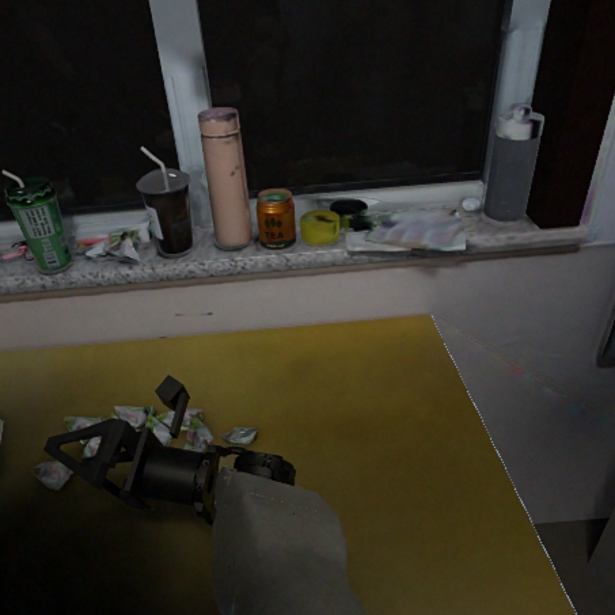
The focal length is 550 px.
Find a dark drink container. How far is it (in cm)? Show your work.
Pixel: (178, 239)
Opposite edges: (152, 224), (191, 217)
Span in the image = √((191 - 152)² + (224 - 217)²) = 40 px
True span ≈ 6.8 cm
Depth = focal length · true span / span in the image = 550 · 6.8 / 40 = 93.5 cm
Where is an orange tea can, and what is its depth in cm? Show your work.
Pixel: (273, 217)
Opposite edges: (273, 188), (278, 249)
Span in the image = √((278 - 273)² + (249 - 188)²) = 61 px
True span ≈ 10.6 cm
Depth = focal length · true span / span in the image = 550 · 10.6 / 61 = 95.6 cm
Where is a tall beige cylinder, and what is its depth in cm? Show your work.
Pixel: (224, 219)
Opposite edges: (220, 134), (234, 245)
Span in the image = √((234 - 220)² + (245 - 134)²) = 112 px
True span ≈ 19.3 cm
Depth = focal length · true span / span in the image = 550 · 19.3 / 112 = 94.8 cm
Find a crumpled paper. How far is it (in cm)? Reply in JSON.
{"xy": [46, 473], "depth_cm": 80.4}
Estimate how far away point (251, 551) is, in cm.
41.7
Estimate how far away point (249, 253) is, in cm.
96.3
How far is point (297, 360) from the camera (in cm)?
98.9
